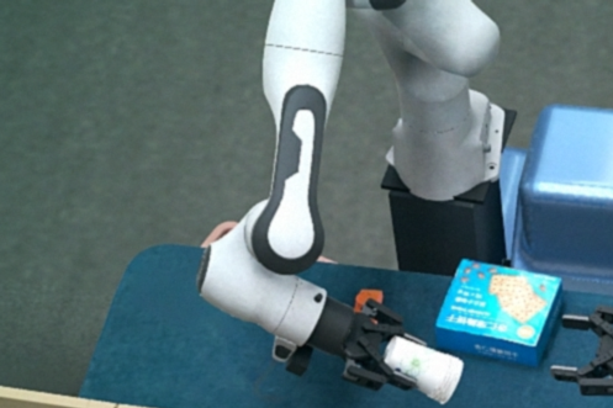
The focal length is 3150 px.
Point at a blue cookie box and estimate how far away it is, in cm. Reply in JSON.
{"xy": [486, 316], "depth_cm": 477.5}
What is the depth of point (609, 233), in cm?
500.6
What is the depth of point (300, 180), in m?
4.331
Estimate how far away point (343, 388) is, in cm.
477.0
